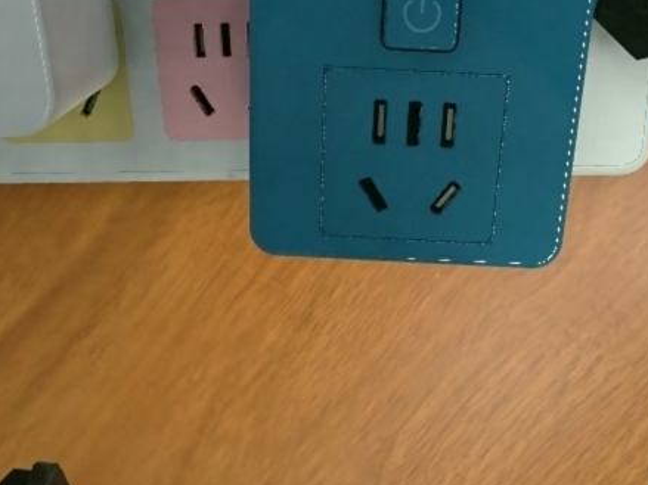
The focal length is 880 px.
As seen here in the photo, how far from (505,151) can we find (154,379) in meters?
0.160

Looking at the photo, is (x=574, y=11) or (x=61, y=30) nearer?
(x=574, y=11)

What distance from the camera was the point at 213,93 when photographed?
0.222 m

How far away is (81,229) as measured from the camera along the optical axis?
0.266m

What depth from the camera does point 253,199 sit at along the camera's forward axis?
16.9 cm

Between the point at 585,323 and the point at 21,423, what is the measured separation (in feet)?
0.601

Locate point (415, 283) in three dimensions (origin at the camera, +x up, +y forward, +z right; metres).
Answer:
(-0.013, 0.267, 0.028)

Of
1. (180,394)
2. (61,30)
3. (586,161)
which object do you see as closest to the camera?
(61,30)

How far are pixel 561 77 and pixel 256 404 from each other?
0.163 meters

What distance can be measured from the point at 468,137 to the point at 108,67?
93 millimetres

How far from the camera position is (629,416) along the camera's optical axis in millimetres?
278

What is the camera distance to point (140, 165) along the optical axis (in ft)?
0.751

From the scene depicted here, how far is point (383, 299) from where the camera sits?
0.269m

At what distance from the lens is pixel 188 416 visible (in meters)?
0.286

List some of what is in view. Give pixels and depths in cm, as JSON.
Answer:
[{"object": "blue plug", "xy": [397, 50], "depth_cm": 15.8}]

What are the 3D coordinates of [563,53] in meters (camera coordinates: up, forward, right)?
(0.034, 0.156, 0.043)

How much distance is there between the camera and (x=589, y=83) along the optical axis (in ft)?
0.708

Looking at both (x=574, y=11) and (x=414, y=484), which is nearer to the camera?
(x=574, y=11)
